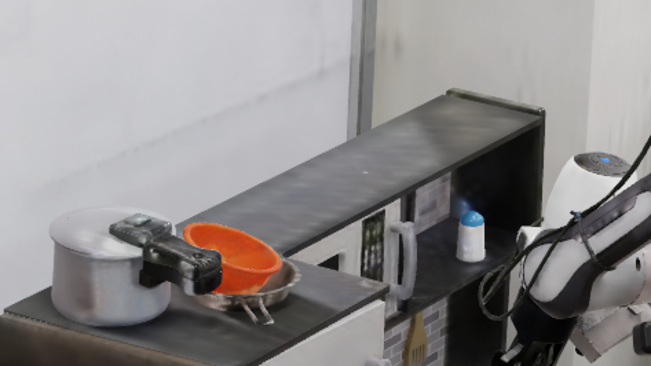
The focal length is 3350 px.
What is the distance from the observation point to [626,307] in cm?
384.3

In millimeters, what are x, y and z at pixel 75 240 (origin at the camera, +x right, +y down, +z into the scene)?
(-258, 59, 3445)

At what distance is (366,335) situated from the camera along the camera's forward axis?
3560 millimetres

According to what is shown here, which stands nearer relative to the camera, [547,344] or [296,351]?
[296,351]

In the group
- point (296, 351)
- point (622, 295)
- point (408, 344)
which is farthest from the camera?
point (408, 344)

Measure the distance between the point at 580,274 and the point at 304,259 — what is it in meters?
0.317

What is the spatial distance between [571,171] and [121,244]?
57.8 centimetres

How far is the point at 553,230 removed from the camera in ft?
11.971

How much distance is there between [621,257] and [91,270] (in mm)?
581

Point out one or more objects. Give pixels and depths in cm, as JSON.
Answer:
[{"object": "large grey pot", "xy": [112, 284], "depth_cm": 343.7}, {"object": "silver frying pan", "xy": [233, 304], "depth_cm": 349.7}]

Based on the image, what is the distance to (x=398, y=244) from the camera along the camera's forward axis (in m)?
3.914

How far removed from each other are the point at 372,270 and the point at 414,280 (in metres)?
0.062

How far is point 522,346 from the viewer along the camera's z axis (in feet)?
12.638

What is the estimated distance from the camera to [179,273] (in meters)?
3.408

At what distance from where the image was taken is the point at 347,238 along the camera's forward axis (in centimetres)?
381.0

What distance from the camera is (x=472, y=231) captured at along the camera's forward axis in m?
4.083

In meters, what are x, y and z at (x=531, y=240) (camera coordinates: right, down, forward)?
(0.235, 0.065, 3.824)

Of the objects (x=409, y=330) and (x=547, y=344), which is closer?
(x=547, y=344)
